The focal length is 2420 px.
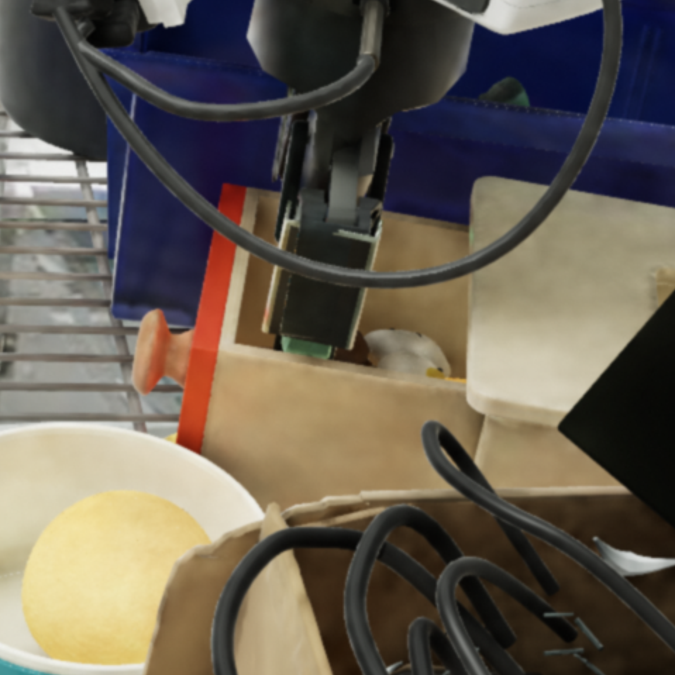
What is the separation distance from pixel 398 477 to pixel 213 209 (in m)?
0.18

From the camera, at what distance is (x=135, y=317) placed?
1005 mm

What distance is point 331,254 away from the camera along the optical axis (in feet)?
2.60

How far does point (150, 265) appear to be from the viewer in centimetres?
98.7

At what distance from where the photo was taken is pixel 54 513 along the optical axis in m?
0.86

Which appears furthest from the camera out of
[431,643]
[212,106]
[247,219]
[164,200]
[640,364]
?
[164,200]

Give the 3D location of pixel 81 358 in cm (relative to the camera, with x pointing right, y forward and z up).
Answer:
(-10.4, 98.6, -0.9)

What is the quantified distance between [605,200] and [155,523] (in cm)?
24.4

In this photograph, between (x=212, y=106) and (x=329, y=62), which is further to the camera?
(x=329, y=62)

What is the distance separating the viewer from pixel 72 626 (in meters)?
0.79

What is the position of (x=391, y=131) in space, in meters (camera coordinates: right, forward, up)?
(0.021, 0.946, 0.080)

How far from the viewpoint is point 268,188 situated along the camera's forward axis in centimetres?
96.2

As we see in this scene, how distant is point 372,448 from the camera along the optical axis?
2.797 feet

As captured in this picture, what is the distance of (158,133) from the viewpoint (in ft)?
3.10

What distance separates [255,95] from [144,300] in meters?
0.12

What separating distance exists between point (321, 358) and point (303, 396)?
0.59 inches

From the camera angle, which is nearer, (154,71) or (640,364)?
(640,364)

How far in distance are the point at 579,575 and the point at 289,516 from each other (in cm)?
8.7

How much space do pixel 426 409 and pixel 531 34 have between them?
0.889ft

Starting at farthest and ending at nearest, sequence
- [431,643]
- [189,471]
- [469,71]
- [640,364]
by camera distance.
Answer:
[469,71]
[189,471]
[640,364]
[431,643]

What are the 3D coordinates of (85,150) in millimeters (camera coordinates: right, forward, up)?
(-116, 1111, 86)

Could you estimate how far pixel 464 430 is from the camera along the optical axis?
846 mm

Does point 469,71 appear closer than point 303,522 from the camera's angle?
No
